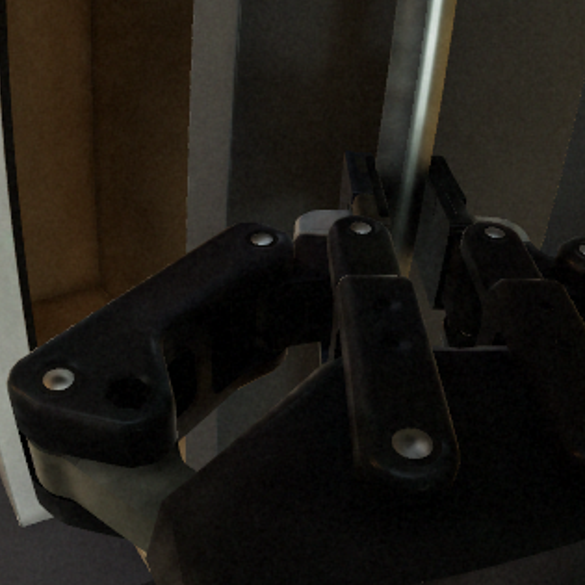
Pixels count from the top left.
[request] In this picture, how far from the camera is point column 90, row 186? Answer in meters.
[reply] It's 0.707 meters away.
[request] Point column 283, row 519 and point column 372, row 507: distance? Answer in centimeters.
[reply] The distance is about 1.0 centimeters.
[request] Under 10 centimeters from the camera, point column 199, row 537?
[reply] Yep.
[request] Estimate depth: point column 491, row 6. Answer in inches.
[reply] About 7.4 inches from the camera.
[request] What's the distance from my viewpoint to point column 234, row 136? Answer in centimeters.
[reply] Roughly 15.8 centimeters from the viewpoint.
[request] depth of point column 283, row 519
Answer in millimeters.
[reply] Point column 283, row 519 sits about 73 millimeters away.
